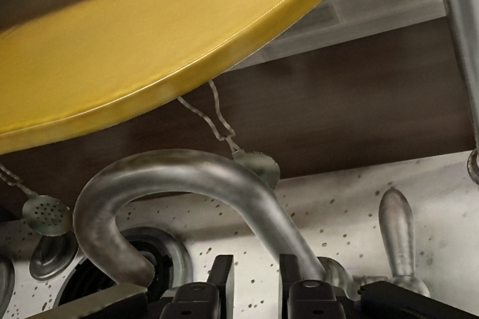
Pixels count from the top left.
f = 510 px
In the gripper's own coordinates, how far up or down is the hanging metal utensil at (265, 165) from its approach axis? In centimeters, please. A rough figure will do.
up 3 cm
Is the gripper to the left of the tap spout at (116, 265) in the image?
no
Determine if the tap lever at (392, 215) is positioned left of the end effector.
no
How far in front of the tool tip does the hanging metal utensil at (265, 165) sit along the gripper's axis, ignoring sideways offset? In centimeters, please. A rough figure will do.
17 cm
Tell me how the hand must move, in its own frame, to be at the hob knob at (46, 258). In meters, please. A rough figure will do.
left 0.20 m, down 0.07 m and forward 0.30 m
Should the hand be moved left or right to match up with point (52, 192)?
left
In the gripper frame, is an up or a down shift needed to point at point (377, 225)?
down
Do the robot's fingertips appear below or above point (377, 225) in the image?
below
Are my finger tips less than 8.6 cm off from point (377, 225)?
no
